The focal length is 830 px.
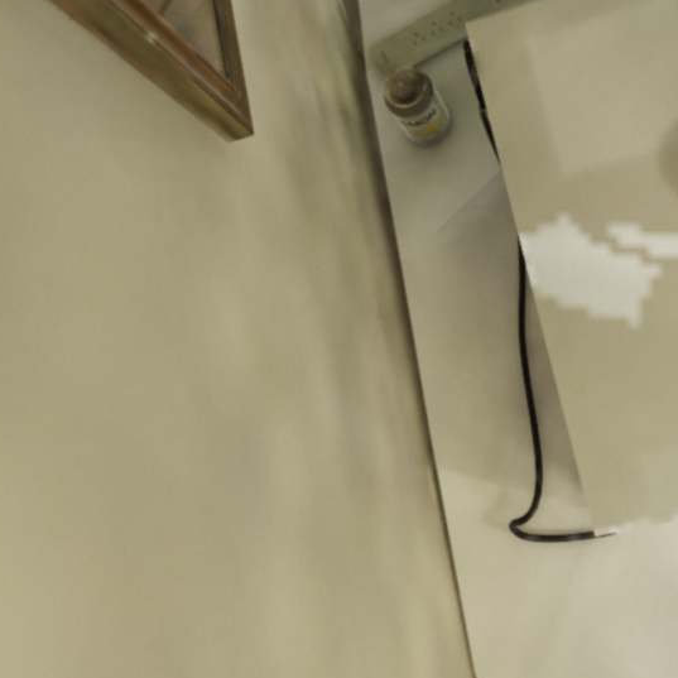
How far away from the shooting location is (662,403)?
0.719 meters

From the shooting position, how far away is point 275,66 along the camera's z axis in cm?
88.9

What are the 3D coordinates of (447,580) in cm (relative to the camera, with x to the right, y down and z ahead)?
(13.9, 30.2, 105.1)

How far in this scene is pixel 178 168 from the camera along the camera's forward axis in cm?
61.2

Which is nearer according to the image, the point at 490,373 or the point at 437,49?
the point at 490,373

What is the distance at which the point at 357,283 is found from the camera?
3.244 feet

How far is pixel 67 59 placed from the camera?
0.507 meters

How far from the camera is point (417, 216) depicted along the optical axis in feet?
3.771

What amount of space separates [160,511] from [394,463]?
49.5cm

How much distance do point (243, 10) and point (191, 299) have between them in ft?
1.278

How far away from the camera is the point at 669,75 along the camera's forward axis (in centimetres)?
75.4

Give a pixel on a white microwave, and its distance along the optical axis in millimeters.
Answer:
(600, 80), 776 millimeters

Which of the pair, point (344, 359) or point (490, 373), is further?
point (490, 373)

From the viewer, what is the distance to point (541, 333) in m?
1.070

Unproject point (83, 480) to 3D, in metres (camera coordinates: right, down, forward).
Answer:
(-0.124, 0.069, 0.430)

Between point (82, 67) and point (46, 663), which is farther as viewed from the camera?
point (82, 67)

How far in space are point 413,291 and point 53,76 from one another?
2.312 ft

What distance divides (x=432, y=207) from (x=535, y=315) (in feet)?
0.688
